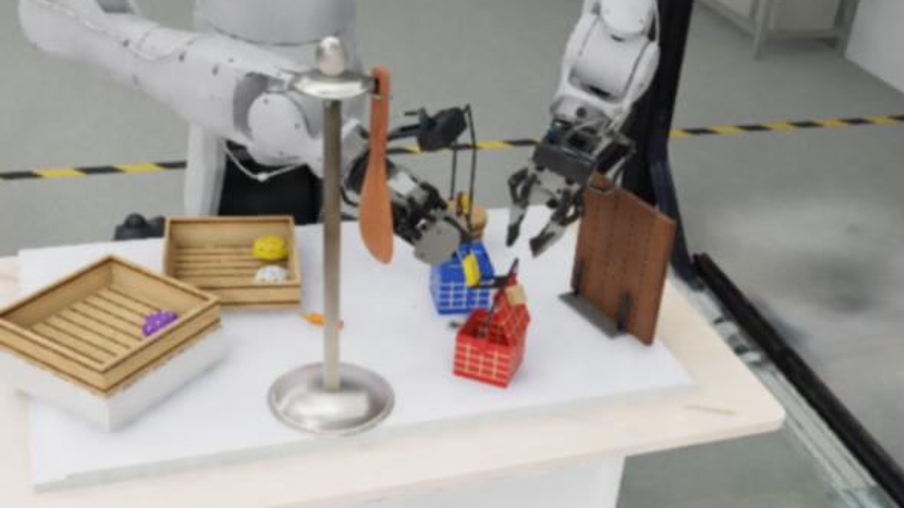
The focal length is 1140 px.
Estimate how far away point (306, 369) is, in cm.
139.5
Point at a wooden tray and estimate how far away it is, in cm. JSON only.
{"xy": [105, 321], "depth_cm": 135.7}
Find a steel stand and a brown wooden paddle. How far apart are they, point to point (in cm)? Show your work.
Steel stand: pixel (343, 412), depth ~ 132.2 cm
Brown wooden paddle: pixel (376, 183), depth ~ 122.6 cm
Gap in the image plane ~ 25.4 cm
Depth gap = 132.2 - 122.6 = 9.6 cm
Total distance = sqrt(gap in the image plane**2 + depth gap**2) = sqrt(25.4**2 + 9.6**2) = 27.2 cm
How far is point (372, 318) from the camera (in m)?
1.513
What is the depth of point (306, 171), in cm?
202.1
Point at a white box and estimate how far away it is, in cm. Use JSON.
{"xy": [203, 352], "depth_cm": 136.4}
